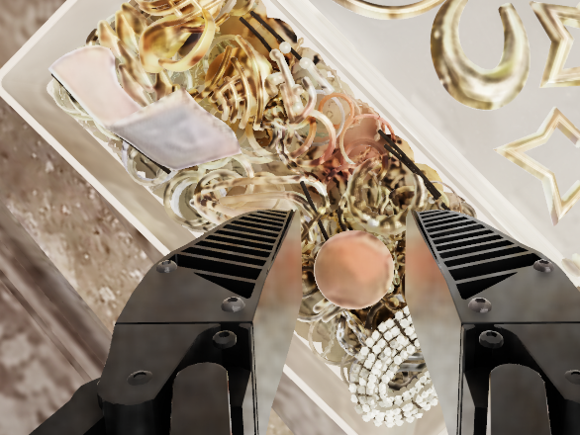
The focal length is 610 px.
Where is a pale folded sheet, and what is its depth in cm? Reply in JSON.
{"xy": [189, 142], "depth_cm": 16.7}
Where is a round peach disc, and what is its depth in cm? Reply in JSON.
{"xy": [366, 261], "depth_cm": 17.3}
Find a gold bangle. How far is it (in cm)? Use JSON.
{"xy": [379, 11], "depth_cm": 16.3}
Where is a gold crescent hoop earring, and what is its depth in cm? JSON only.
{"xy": [508, 78], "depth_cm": 16.6}
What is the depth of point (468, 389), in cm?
9.4
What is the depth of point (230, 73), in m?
0.17
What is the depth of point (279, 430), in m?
0.68
